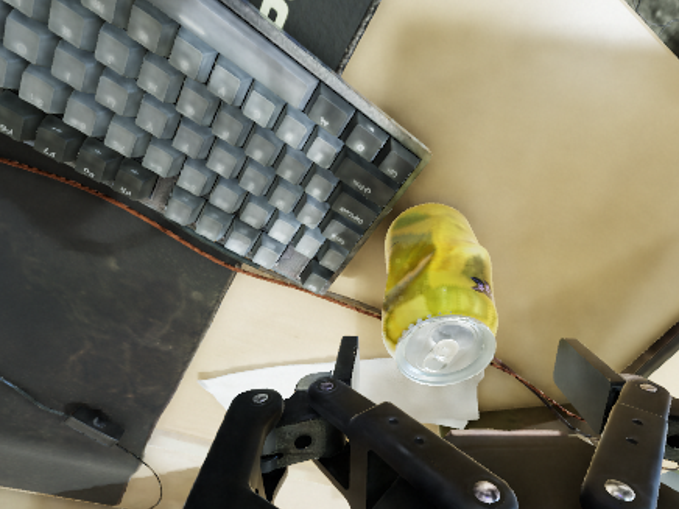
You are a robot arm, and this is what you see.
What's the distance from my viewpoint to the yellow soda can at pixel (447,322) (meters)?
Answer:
0.174
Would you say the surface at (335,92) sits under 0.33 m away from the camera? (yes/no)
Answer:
yes
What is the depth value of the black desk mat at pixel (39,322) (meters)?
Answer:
0.376
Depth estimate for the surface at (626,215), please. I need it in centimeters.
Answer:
24.9
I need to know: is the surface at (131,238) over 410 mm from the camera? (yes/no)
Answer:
no
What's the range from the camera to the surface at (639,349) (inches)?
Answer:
12.6
